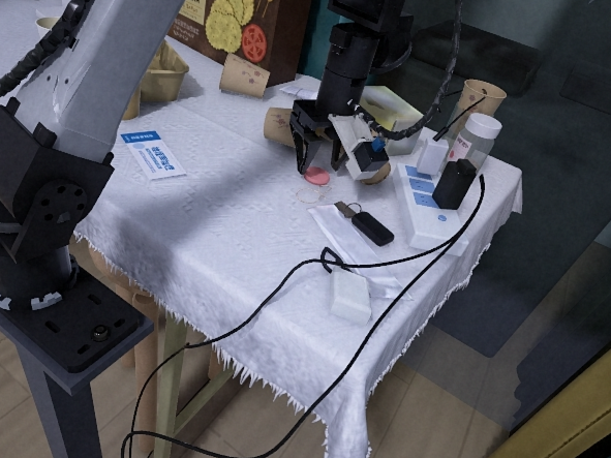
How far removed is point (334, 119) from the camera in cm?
56.3

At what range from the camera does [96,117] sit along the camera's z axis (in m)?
0.311

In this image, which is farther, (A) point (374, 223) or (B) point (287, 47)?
(B) point (287, 47)

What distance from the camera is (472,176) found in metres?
0.593

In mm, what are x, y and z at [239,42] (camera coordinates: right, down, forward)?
(-135, -378, 883)

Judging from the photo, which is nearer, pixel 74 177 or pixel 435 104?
pixel 74 177

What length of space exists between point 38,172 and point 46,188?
0.041 feet

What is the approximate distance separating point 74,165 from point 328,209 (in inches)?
14.06

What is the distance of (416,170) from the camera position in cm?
70.0

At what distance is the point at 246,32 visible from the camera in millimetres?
861

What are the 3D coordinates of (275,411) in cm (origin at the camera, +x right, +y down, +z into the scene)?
(-8.0, 48.6, 115.4)

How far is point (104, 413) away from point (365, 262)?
2.835 ft

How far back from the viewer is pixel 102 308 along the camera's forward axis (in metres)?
0.375

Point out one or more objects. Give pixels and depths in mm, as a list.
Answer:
- black car key (374, 231): 573 mm
- white strip (352, 255): 544 mm
- white block (353, 287): 472 mm

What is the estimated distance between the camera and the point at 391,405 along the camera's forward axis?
1249mm

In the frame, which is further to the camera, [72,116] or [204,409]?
[204,409]

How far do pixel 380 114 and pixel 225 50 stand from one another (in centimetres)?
38.5

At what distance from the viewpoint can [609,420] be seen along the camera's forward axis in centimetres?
80.0
